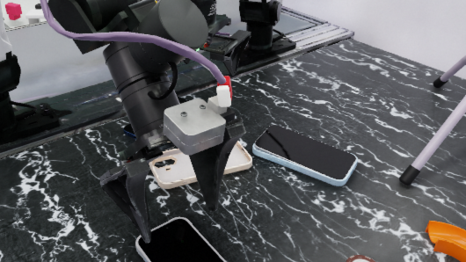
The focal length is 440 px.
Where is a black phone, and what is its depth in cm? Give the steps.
Position in the image: (284, 145)
Endpoints: (261, 135), (350, 168)
Size in the image = sqrt((350 - 261)**2 + (168 - 135)**2) = 95 px
Real size ~ 14.5 cm
Depth = focal length * real size / size in the image = 440 * 14.5 / 95 = 67.2 cm
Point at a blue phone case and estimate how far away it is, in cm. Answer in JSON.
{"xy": [275, 160], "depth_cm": 67.7}
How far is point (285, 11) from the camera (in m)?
1.310
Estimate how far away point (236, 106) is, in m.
0.834
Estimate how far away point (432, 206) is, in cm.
59.7
